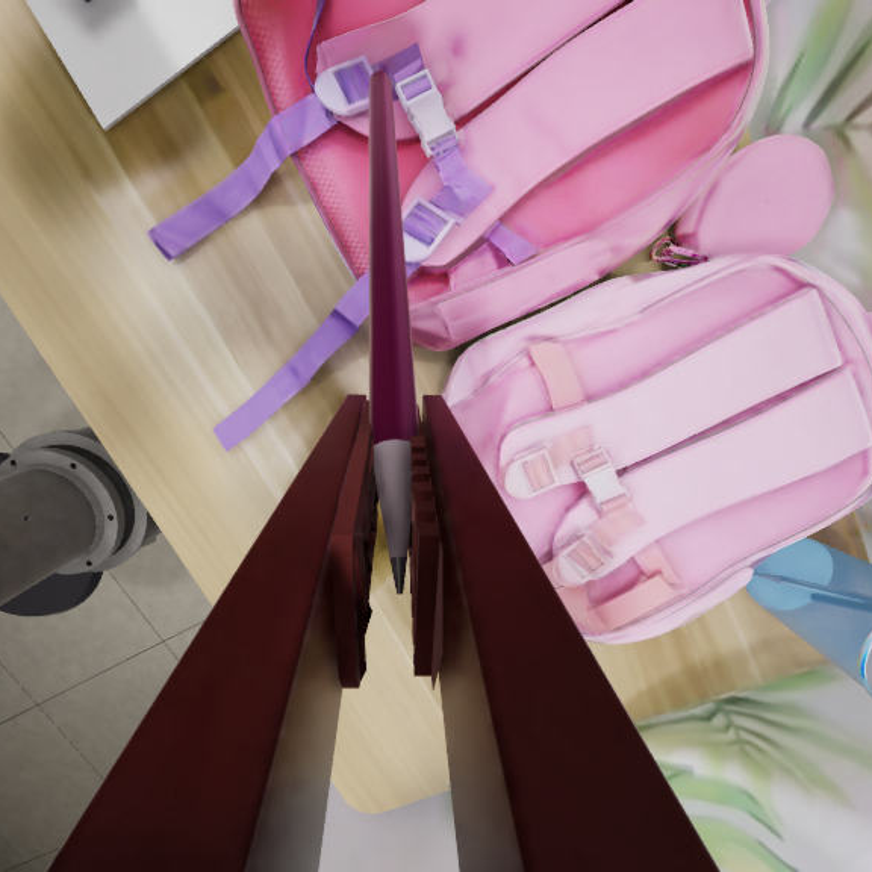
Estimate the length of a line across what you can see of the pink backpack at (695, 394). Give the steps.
Physical size ~ 25.4 cm
Opposite edges: (625, 275), (784, 546)
Size in pixels = sqrt((784 - 625)**2 + (546 - 275)**2) = 314 px
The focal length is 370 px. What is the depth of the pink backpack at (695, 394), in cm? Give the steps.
Depth = focal length * physical size / size in pixels = 370 * 25.4 / 314 = 29.9 cm
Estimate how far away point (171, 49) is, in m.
0.280
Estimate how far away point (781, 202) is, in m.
0.269
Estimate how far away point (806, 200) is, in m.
0.267
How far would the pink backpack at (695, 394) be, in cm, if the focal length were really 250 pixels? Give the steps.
Depth = focal length * physical size / size in pixels = 250 * 25.4 / 314 = 20.2 cm
